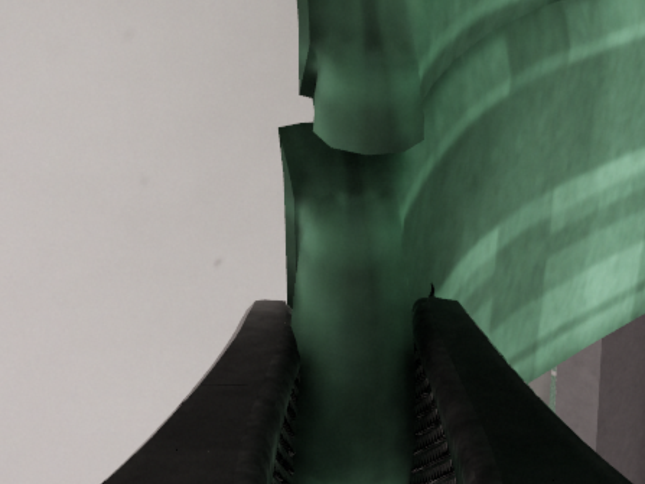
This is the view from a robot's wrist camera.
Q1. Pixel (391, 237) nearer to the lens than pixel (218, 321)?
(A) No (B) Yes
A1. (B)

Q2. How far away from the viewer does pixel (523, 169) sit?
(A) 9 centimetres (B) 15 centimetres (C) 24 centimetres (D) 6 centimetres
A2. (B)

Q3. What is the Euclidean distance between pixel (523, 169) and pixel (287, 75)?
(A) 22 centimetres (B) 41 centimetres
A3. (A)

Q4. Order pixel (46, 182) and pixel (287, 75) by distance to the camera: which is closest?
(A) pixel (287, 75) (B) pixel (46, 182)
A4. (B)

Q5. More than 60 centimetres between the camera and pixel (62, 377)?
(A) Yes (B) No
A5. (B)

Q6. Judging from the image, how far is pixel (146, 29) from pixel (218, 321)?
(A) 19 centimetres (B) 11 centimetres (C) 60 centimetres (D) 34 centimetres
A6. (B)

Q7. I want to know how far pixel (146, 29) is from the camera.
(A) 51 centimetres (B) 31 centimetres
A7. (B)

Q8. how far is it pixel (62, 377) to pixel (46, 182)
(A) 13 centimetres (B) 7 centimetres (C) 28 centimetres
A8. (B)

